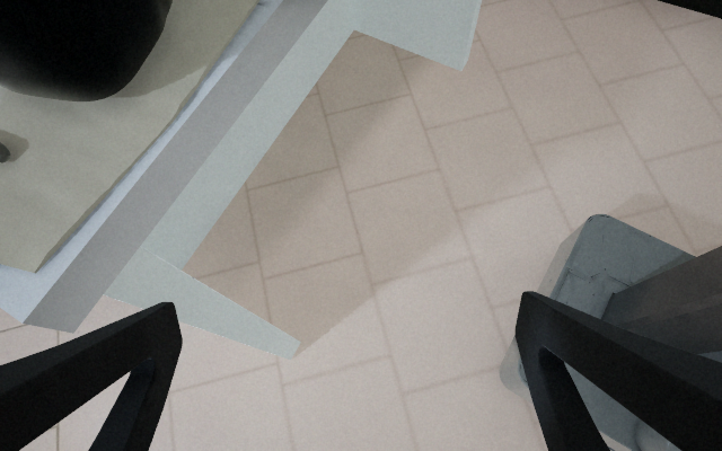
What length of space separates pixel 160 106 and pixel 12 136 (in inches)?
5.43

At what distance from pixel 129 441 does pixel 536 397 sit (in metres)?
0.091

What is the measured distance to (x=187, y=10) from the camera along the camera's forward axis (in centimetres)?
45.2

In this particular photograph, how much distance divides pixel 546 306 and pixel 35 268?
40.5 cm

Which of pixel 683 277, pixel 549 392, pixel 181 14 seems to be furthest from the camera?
pixel 683 277

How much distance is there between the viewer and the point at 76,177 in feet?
1.267

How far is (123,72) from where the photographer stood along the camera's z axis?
0.380 metres

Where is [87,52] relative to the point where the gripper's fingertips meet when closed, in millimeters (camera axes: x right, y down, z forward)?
(-208, -158, 222)

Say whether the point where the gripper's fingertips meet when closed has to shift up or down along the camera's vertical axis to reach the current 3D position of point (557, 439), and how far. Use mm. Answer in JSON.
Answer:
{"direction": "down", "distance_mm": 21}

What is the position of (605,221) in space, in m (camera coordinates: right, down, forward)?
(0.635, -0.010, 1.132)

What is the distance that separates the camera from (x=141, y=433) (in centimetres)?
9.6

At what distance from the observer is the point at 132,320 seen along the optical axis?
95 mm

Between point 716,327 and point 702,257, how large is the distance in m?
0.118

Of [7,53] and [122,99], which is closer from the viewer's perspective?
[7,53]

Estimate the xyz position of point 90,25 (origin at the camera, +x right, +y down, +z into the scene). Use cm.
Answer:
(-20.3, -15.0, 32.7)

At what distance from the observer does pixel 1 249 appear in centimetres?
36.5

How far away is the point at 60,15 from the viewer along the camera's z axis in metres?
0.303

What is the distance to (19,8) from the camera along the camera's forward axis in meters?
0.285

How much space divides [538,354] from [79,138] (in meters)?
0.441

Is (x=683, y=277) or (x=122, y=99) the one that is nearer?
(x=122, y=99)

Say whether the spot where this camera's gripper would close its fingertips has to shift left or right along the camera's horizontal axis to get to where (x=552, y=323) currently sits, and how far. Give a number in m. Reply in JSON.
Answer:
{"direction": "right", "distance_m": 0.045}

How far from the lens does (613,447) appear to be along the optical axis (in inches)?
40.52

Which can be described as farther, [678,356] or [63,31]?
[63,31]

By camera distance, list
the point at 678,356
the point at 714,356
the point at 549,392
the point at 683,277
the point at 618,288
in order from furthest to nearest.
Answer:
1. the point at 618,288
2. the point at 714,356
3. the point at 683,277
4. the point at 549,392
5. the point at 678,356

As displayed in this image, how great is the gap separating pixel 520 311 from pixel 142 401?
93 millimetres

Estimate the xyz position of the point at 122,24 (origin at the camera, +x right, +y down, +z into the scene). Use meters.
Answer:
(-0.194, -0.164, 0.354)

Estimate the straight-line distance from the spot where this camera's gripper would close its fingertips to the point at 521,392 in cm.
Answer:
114.0
